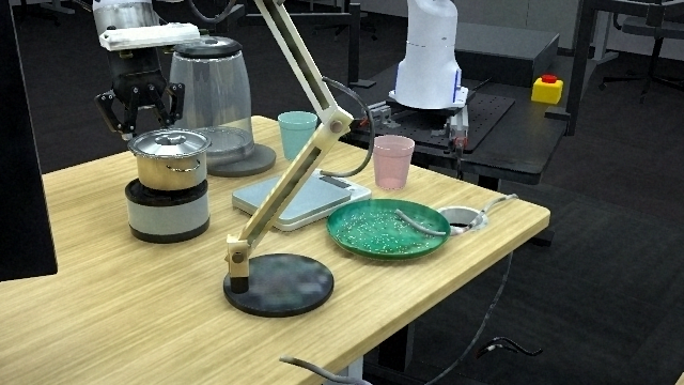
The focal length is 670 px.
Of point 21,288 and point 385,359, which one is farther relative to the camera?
point 385,359

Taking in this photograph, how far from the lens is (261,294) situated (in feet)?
2.833

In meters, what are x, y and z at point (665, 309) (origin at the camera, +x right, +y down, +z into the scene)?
(1.060, 0.384, 2.205)

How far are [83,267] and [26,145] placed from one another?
1.216ft

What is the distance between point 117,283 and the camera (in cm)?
90.4

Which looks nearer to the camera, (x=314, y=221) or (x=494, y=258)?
(x=494, y=258)

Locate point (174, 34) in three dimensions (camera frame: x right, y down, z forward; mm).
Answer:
(-243, -229, 976)

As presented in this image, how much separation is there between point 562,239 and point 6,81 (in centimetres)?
238.7

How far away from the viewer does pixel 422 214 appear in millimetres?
1100

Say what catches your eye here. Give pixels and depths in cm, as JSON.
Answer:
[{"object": "silver cookware", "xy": [168, 139], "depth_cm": 99.5}, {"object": "pink cup", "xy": [398, 166], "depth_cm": 118.1}, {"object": "green plate", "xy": [376, 240], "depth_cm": 102.7}, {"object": "silver pot", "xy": [165, 171], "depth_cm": 97.4}]

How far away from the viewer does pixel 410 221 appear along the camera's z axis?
106.9 centimetres

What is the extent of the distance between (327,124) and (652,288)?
1.929 metres

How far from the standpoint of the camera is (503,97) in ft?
6.065

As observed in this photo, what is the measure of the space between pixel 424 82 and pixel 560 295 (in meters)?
1.089

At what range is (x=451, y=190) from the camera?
121.1 cm

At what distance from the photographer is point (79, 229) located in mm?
1048

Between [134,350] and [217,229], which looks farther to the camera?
[217,229]

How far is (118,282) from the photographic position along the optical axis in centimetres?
90.7
